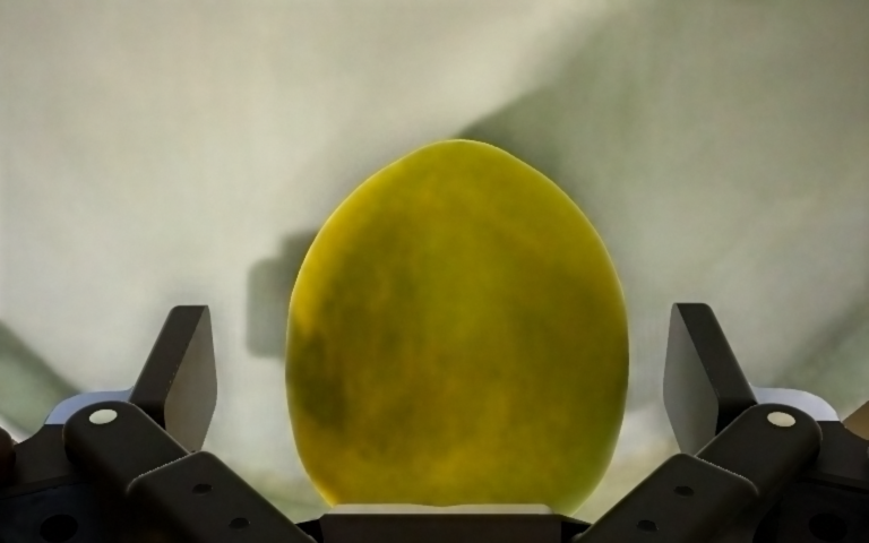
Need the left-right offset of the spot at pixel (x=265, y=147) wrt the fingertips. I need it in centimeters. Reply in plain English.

The sideways correction needed to align the end effector with the spot at pixel (x=265, y=147) is 3.5cm left.

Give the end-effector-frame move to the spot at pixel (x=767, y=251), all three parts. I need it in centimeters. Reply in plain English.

The move that takes the tool tip to the spot at pixel (x=767, y=251), in its own frame, is 7.2cm right, 0.6cm up and 2.1cm forward.

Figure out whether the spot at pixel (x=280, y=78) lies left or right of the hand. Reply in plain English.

With the gripper as reference, the spot at pixel (x=280, y=78) sits to the left.

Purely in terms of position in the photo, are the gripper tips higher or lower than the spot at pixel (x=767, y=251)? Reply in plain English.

In the photo, the gripper tips appear lower than the spot at pixel (x=767, y=251).

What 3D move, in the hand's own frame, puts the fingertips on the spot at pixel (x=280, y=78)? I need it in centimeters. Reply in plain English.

The hand-frame displacement from the fingertips to the spot at pixel (x=280, y=78) is 3.1cm left, 4.7cm up and 0.8cm forward.

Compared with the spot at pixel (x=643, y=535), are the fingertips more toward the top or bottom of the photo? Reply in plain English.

The fingertips are nearer the top of the photo than the spot at pixel (x=643, y=535).

